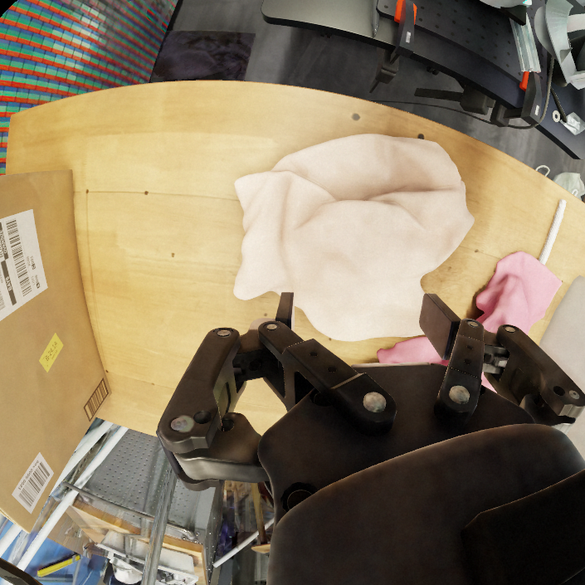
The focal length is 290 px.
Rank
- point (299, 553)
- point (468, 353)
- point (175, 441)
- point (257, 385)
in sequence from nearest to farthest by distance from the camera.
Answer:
point (299, 553), point (175, 441), point (468, 353), point (257, 385)

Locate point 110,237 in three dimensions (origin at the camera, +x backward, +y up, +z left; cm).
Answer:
(-33.5, 7.7, 24.9)

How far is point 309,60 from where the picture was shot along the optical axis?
91.9 cm

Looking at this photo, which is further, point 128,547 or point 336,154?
point 128,547

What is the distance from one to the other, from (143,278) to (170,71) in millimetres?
1094

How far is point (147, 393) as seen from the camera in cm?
43.7

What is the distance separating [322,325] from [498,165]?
31.5 cm

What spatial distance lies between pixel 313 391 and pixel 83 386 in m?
0.439

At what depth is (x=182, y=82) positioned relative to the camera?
0.260 meters

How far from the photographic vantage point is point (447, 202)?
0.247m

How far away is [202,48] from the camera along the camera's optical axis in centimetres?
84.3

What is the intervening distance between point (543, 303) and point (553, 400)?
1.280 feet

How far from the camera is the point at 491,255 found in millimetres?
326

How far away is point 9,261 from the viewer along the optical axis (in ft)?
0.663

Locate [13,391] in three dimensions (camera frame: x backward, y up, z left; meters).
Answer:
(-0.200, -0.107, 0.318)

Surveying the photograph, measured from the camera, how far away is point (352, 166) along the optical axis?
0.268 meters

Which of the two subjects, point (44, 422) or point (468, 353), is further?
point (44, 422)
